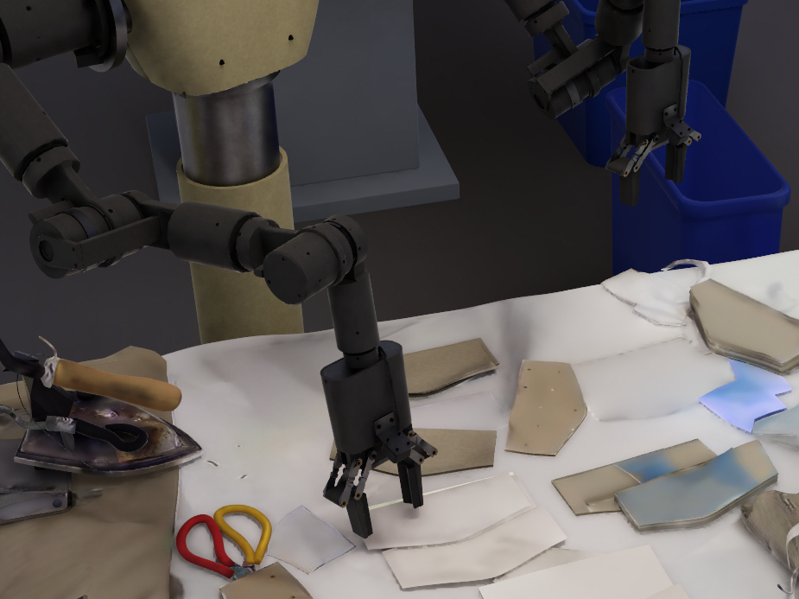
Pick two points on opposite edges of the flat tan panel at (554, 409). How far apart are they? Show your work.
True size ~ 9.3 cm
Endpoints: (513, 403), (586, 414)
Size in pixels = sqrt((586 - 513)**2 + (414 - 403)**2) = 74 px
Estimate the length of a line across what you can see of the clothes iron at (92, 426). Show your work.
True size ~ 12.8 cm
Endpoints: (76, 472), (112, 373)
Size in pixels = sqrt((112 - 76)**2 + (472 - 373)**2) = 105 px
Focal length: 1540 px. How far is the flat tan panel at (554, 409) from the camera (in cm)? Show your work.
Distance from the camera = focal length * true size / size in pixels = 1540 * 9.3 / 74 = 193.5 cm
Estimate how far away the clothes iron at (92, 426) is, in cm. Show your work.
Distance from the camera = focal length * true size / size in pixels = 1540 * 12.8 / 105 = 187.7 cm
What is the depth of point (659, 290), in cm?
214.1
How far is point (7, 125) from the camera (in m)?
1.706
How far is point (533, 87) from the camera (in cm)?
217.6
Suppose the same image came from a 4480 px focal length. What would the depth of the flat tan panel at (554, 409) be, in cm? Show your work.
Distance from the camera = focal length * true size / size in pixels = 4480 * 9.3 / 74 = 563.0 cm
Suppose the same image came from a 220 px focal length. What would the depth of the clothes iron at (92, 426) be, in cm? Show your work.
Distance from the camera = focal length * true size / size in pixels = 220 * 12.8 / 105 = 26.8 cm
